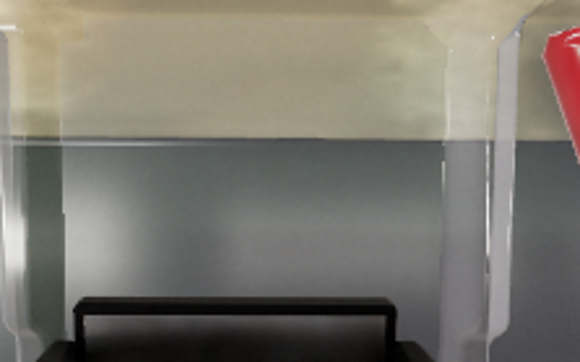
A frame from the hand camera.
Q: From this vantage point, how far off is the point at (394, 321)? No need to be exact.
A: approx. 10 cm
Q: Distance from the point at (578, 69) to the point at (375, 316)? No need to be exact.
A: approx. 6 cm
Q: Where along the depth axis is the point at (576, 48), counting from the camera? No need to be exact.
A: approx. 12 cm
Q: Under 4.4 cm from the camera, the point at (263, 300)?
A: no
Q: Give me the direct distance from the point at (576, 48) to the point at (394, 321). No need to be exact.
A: approx. 6 cm
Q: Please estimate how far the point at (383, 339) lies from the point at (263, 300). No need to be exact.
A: approx. 2 cm
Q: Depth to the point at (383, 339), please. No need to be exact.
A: approx. 10 cm
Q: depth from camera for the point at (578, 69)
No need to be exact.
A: approx. 12 cm
